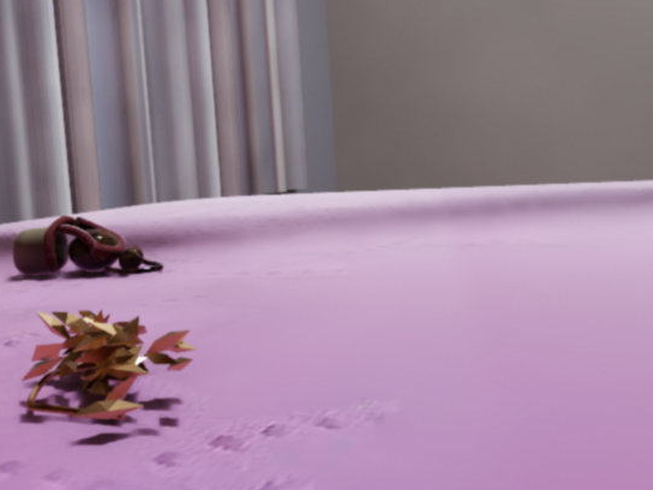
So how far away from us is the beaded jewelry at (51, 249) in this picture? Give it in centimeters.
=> 23 cm
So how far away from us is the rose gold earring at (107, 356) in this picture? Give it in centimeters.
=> 11 cm
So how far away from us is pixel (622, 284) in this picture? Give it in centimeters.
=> 18 cm
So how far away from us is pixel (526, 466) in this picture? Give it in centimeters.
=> 8 cm
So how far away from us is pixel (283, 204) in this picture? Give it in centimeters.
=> 48 cm
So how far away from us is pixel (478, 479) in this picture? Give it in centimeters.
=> 8 cm
